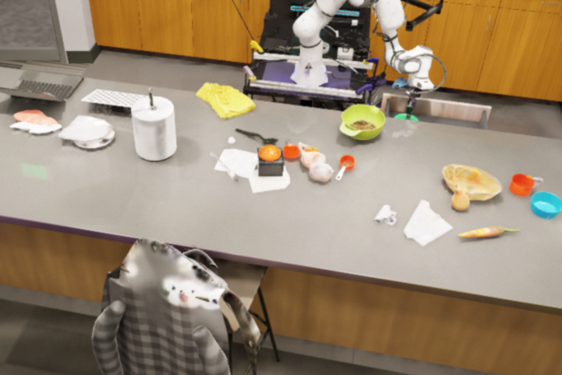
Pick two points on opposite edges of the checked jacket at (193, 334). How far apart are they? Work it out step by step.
Actual size ≈ 62.3 cm
Edge pixels: (101, 302), (256, 356)
Apparent size = sqrt((256 - 101)^2 + (356 - 302)^2) = 164 px
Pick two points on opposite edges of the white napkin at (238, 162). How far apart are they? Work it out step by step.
Actual size ≈ 15.9 cm
Edge pixels: (219, 158), (255, 166)
Apparent size = sqrt((255 - 219)^2 + (166 - 158)^2) = 37 px
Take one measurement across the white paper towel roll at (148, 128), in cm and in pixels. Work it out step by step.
Actual size ≈ 16.7 cm
Edge pixels: (133, 130), (174, 126)
Apparent size = sqrt((174 - 133)^2 + (130 - 126)^2) = 41 px
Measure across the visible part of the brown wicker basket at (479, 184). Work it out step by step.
Actual size ≈ 22.9 cm
Edge pixels: (443, 167), (494, 195)
Apparent size = sqrt((494 - 443)^2 + (195 - 167)^2) = 58 px
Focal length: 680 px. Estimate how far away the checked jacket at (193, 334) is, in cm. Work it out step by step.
Distance from the camera = focal length * actual size / apparent size = 680 * 62.3 / 164 = 258.3 cm
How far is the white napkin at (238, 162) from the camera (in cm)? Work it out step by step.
Distance from the camera = focal length * actual size / apparent size = 680 * 15.9 / 37 = 292.2 cm
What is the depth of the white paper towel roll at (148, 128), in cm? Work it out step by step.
Distance from the camera = focal length * actual size / apparent size = 680 * 16.7 / 41 = 277.0 cm
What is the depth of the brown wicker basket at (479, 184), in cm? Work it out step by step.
Distance from the camera = focal length * actual size / apparent size = 680 * 22.9 / 58 = 268.5 cm
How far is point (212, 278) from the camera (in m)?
2.204
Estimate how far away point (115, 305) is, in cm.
232.0
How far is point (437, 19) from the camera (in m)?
4.415
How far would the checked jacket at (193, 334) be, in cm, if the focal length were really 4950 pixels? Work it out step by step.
Distance from the camera = focal length * actual size / apparent size = 4950 * 62.3 / 164 = 1880.4 cm
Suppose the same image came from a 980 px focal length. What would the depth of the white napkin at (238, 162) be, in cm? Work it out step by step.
Distance from the camera = focal length * actual size / apparent size = 980 * 15.9 / 37 = 421.1 cm
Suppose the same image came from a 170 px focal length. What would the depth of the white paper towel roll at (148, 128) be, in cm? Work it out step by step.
Distance from the camera = focal length * actual size / apparent size = 170 * 16.7 / 41 = 69.2 cm
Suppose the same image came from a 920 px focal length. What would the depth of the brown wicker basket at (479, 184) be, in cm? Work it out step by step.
Distance from the camera = focal length * actual size / apparent size = 920 * 22.9 / 58 = 363.2 cm
